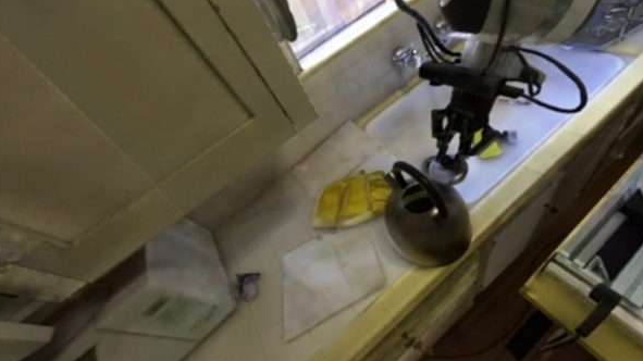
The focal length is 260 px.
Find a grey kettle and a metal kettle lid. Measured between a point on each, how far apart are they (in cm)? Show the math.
Grey kettle: at (443, 224), depth ~ 49.4 cm
Metal kettle lid: at (439, 172), depth ~ 52.4 cm
Offset in the image plane ~ 9.9 cm
Depth offset = 52.4 - 49.4 = 3.0 cm
Straight-line distance = sqrt(offset in the image plane**2 + depth offset**2) = sqrt(9.9**2 + 3.0**2) = 10.3 cm
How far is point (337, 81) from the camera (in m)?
0.826
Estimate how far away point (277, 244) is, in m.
0.738
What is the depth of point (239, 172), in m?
0.436
